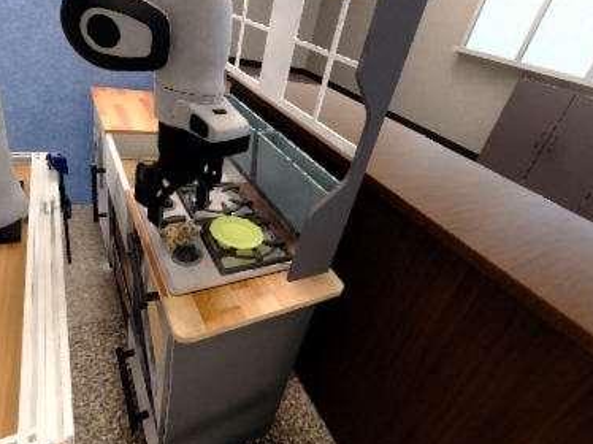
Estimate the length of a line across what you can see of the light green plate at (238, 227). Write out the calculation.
Actual span ~ 9.2 cm
Edge pixels: (211, 226), (263, 239)
Apparent span = sqrt((263 - 211)**2 + (239 - 226)**2) = 54 px
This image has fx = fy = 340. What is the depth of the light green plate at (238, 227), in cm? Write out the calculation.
Depth = focal length * actual span / apparent span = 340 * 9.2 / 54 = 57.9 cm
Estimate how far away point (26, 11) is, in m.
1.028
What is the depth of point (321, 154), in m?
0.836
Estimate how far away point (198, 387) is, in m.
0.599
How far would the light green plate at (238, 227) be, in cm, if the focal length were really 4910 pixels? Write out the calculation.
Depth = focal length * actual span / apparent span = 4910 * 9.2 / 54 = 836.5 cm
